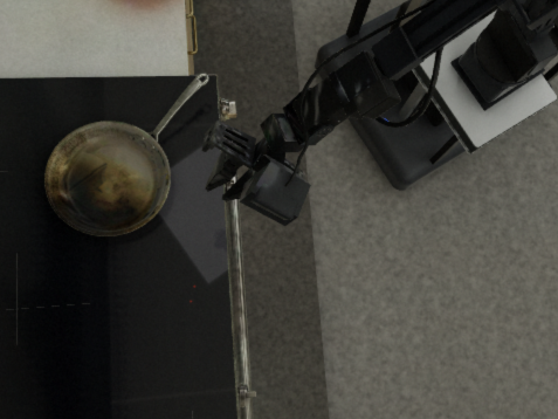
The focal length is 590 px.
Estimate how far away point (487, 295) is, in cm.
205.0
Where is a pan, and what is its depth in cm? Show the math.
Location: (109, 187)
Edge pixels: (121, 121), (160, 208)
Size in the image = sqrt((160 - 121)^2 + (208 - 121)^2) = 95 px
Real size: about 17.0 cm
Depth = focal length * real size / size in the image = 590 * 17.0 / 95 = 105.6 cm
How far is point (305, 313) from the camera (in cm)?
193.6
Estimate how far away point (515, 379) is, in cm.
200.5
